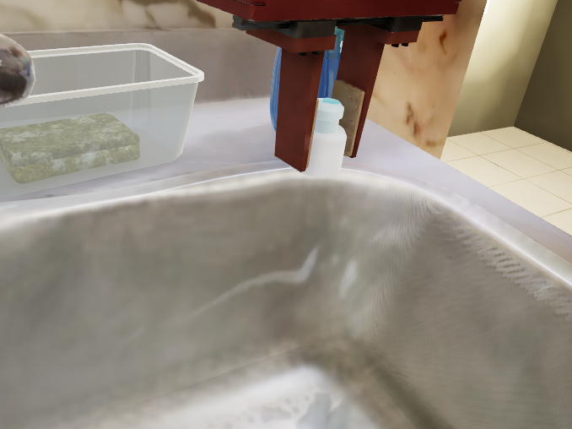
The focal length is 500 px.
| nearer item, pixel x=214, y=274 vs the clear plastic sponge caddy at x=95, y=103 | clear plastic sponge caddy at x=95, y=103 |
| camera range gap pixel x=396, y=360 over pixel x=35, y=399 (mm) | 76 |
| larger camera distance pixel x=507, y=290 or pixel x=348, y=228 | pixel x=348, y=228 |
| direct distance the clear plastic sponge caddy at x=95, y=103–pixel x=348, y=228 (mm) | 241 |
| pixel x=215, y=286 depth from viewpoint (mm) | 440 |
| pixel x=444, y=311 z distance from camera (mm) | 414 |
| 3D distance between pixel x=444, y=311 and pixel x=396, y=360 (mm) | 89 |
